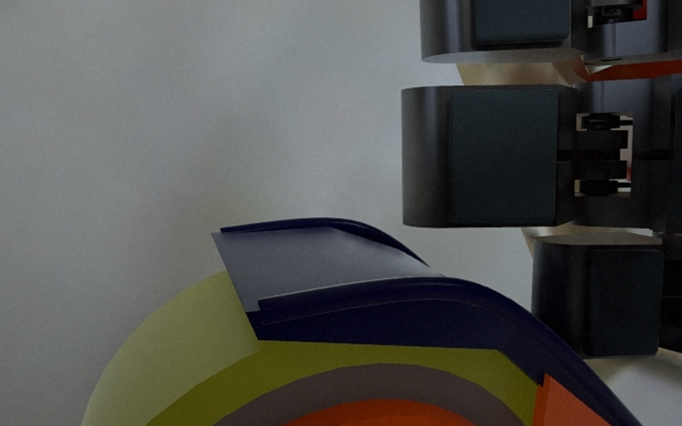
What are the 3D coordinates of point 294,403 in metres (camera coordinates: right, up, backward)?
(-0.007, -0.029, -0.090)

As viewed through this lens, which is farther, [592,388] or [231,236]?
[231,236]

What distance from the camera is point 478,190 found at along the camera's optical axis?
98 millimetres

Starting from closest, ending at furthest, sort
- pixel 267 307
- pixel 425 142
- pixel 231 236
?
pixel 267 307 < pixel 425 142 < pixel 231 236

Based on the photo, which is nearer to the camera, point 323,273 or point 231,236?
point 323,273

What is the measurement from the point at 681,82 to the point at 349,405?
0.074 m

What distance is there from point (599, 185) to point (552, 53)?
0.026 metres

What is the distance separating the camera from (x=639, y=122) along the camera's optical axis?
10.1 cm

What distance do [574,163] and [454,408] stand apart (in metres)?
0.048

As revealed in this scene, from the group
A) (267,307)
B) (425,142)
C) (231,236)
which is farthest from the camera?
(231,236)

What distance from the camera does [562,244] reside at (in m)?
0.119

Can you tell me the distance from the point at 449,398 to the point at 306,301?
0.033 meters

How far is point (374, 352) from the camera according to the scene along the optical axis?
92mm

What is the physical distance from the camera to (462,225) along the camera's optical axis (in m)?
0.102

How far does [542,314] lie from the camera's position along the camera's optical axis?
12.3 cm

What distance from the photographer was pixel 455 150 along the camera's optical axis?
98mm

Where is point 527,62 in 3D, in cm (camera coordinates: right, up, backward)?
(3.6, 2.9, -11.2)

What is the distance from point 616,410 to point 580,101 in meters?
0.056

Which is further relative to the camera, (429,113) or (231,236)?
(231,236)

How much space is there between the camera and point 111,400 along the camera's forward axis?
10.5 centimetres

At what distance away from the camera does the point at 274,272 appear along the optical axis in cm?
10.1

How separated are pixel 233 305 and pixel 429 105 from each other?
5.0 centimetres

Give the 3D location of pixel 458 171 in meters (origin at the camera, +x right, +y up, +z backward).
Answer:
(0.020, 0.007, -0.098)
